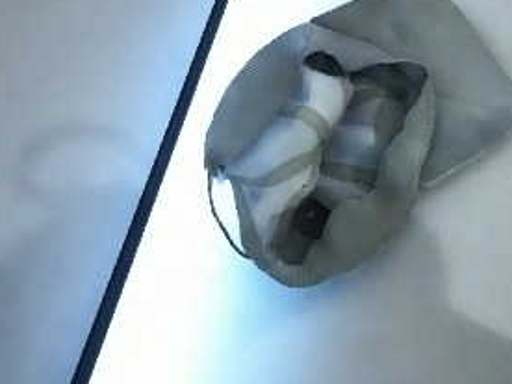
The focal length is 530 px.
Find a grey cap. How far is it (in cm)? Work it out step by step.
Position in the image: (327, 175)
Edge pixels: (268, 42), (415, 204)
Span in the image = sqrt((415 - 268)^2 + (204 - 42)^2) = 219 px
Actual span: about 17.6 cm
Distance from the camera = focal length * actual span / span in the image = 530 * 17.6 / 219 = 42.6 cm
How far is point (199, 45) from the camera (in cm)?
44.0
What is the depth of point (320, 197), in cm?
40.8
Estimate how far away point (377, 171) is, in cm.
41.3
